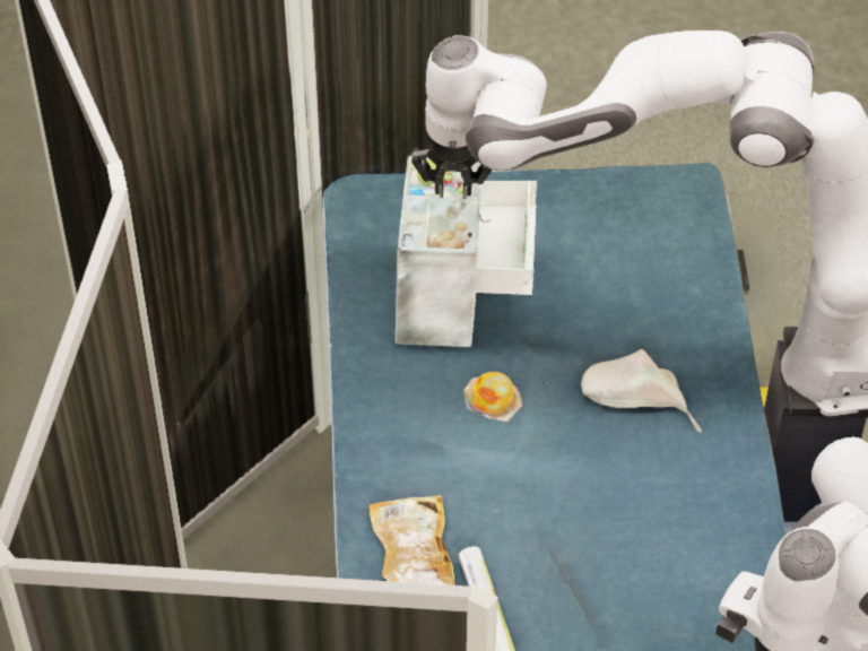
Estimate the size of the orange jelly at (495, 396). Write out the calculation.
Physical span ≈ 9.8 cm
Edges: (467, 385), (521, 406)
Apparent span = sqrt((521 - 467)^2 + (406 - 385)^2) = 58 px
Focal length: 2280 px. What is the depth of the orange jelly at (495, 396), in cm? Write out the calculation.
Depth = focal length * physical span / apparent span = 2280 * 9.8 / 58 = 385.2 cm
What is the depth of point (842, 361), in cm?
367.0
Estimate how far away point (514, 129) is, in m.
3.334
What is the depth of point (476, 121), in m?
3.364
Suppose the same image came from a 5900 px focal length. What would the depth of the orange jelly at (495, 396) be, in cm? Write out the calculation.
Depth = focal length * physical span / apparent span = 5900 * 9.8 / 58 = 996.9 cm
